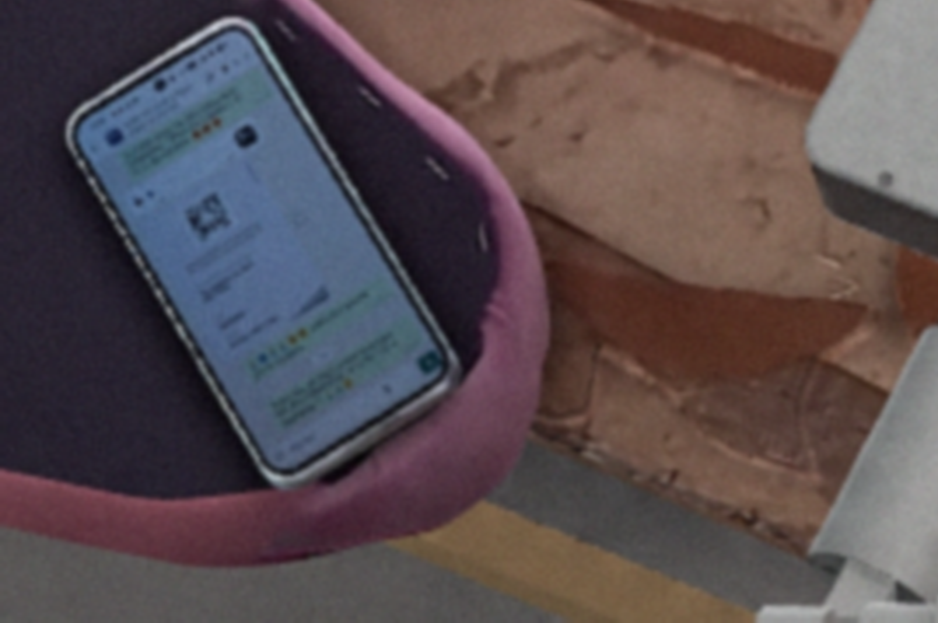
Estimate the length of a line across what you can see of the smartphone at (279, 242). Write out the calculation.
Physical size ≈ 7.7 cm
Opposite edges: (168, 310), (356, 196)
Size in the image = √((356 − 168)² + (310 − 196)²) = 220 px
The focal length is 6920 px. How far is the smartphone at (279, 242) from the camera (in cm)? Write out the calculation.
Distance from the camera = focal length × physical size / size in the image = 6920 × 7.7 / 220 = 242.2 cm
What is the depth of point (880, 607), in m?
1.963
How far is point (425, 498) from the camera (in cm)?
245.2
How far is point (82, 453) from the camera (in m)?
2.440
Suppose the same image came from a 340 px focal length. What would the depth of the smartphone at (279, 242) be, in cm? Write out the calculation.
Distance from the camera = focal length × physical size / size in the image = 340 × 7.7 / 220 = 11.9 cm
